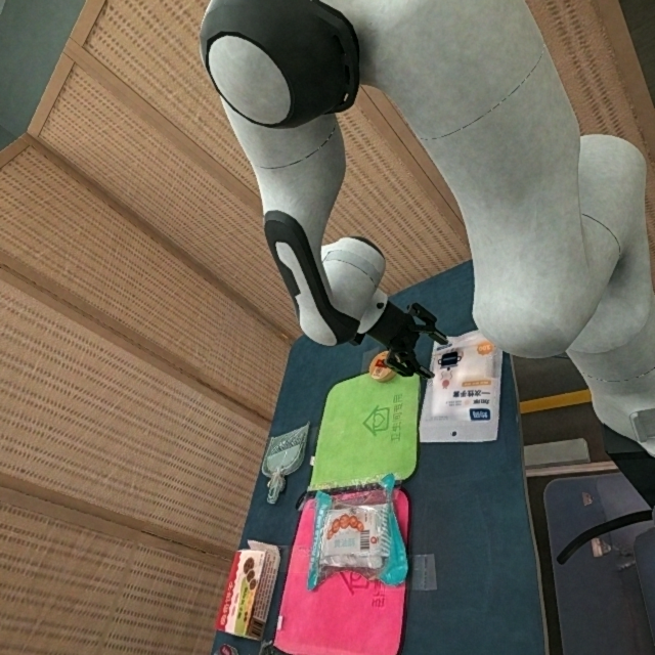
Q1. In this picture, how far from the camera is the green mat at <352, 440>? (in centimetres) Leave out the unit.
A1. 99.2

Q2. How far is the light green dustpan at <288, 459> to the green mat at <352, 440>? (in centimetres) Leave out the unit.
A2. 19.9

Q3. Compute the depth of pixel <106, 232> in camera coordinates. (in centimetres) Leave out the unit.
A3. 152.2

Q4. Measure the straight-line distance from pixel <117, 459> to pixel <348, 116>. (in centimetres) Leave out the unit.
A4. 118.8

